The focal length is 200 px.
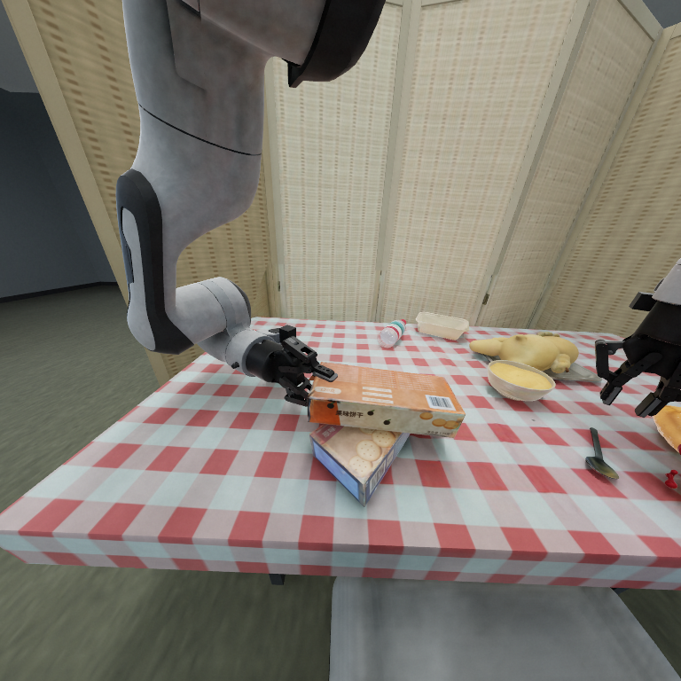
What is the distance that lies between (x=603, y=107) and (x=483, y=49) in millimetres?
525

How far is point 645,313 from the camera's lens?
88.0 centimetres

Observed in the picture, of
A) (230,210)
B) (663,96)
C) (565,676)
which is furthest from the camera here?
(663,96)

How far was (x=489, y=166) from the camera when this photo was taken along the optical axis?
738 mm

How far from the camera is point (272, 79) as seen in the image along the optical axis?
2.111 ft

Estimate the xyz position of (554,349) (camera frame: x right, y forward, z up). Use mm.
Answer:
(544, 514, -24)

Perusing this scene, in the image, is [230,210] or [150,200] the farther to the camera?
[230,210]

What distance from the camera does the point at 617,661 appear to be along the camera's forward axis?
14.35 inches

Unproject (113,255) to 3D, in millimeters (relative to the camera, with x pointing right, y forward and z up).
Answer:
(-605, 539, 225)

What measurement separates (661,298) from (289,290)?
0.963m

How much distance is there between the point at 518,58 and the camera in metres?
0.625

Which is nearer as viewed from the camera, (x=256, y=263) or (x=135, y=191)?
(x=135, y=191)

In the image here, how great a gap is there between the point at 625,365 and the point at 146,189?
2.241 ft

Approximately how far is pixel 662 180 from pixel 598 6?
0.631 metres

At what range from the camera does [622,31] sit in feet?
2.097

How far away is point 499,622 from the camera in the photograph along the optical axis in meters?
0.400

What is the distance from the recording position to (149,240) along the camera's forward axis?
0.219 meters
